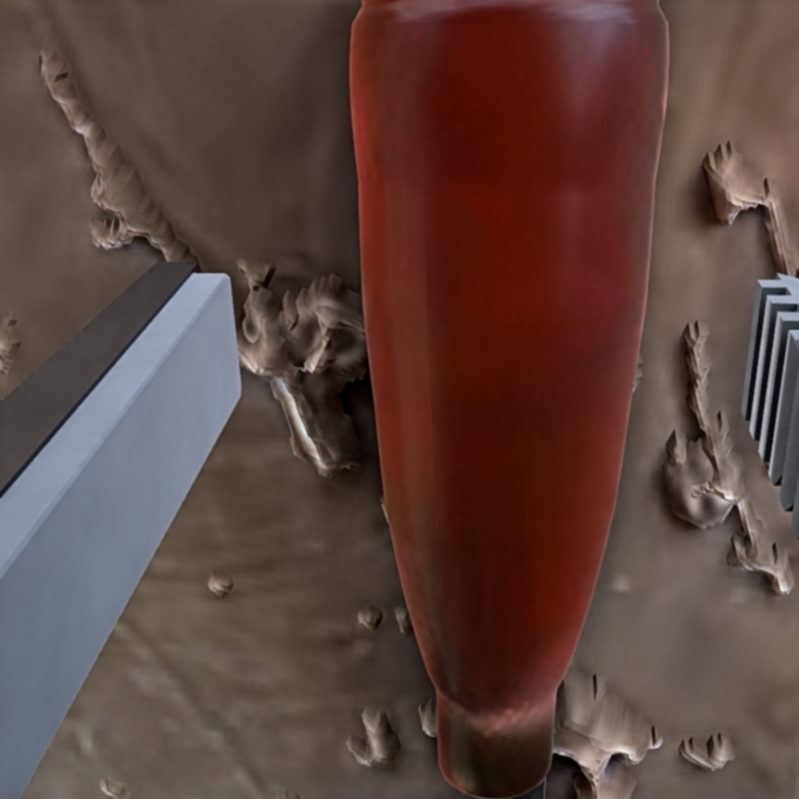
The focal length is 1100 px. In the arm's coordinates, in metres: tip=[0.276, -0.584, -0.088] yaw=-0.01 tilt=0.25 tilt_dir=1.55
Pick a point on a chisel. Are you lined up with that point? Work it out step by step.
Chisel: pixel (515, 171)
Where the gripper would land: (495, 326)
Error right in the image ≈ 0.002 m
Error up in the image ≈ 0.015 m
Image right, in the arm's axes = (cos(yaw), sin(yaw)) = (cos(-0.01), sin(-0.01)) = (1.000, -0.010)
Image up, in the arm's axes = (-sin(yaw), cos(yaw)) = (0.010, 1.000)
Move = error right * image right + error up * image up = 0.002 * (1.000, -0.010) + 0.015 * (0.010, 1.000) = (0.002, 0.015) m
New position = tip + move = (0.276, -0.584) + (0.002, 0.015) = (0.278, -0.569) m
Distance to move = sqrt(0.002^2 + 0.015^2) = 0.015 m
Lined up (within 0.02 m)? 0.015 < 0.02, so yes
